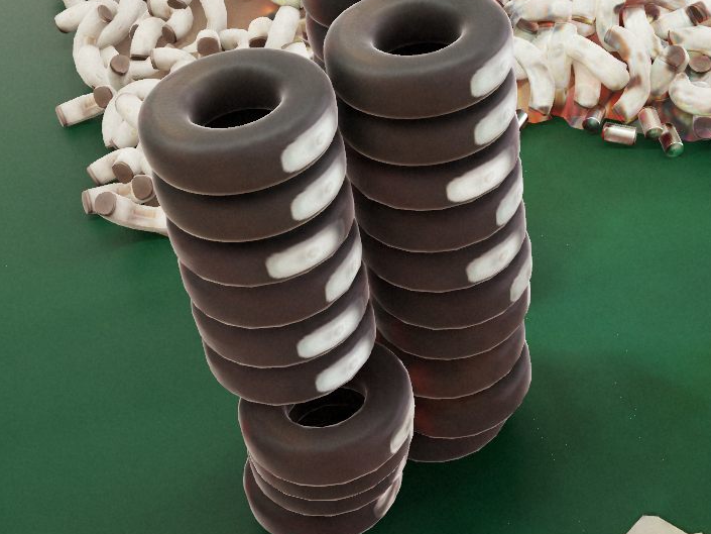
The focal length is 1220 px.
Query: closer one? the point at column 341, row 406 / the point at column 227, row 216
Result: the point at column 227, row 216
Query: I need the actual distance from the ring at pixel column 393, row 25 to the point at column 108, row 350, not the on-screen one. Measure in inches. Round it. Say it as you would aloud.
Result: eleven inches
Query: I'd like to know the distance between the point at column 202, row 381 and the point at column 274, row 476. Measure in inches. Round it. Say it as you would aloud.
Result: five inches
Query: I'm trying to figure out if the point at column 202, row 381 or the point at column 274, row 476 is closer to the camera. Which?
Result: the point at column 274, row 476
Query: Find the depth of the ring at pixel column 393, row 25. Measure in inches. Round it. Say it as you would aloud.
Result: eighteen inches
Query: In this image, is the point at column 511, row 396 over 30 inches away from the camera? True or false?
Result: false
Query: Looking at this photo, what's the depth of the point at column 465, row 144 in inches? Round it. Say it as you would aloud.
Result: seventeen inches
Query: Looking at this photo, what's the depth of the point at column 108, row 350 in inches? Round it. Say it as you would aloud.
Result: twenty-five inches
